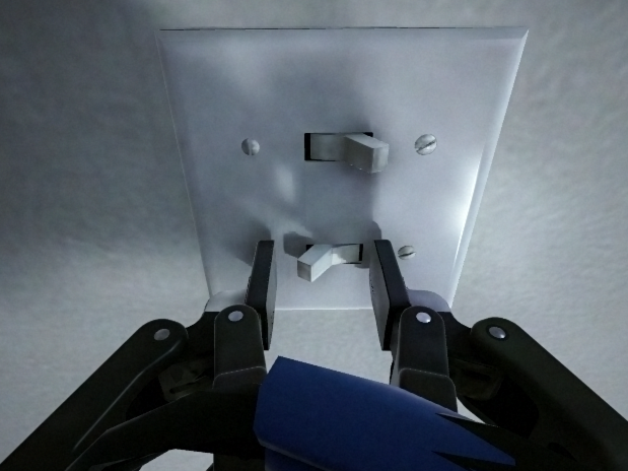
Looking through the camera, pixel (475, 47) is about 10.6 cm away.
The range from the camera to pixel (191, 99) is 11.3 cm.
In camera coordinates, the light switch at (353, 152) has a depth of 11.7 cm.
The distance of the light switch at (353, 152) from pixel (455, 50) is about 4.2 cm.
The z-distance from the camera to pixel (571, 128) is 12.4 cm.
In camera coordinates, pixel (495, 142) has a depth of 12.4 cm.
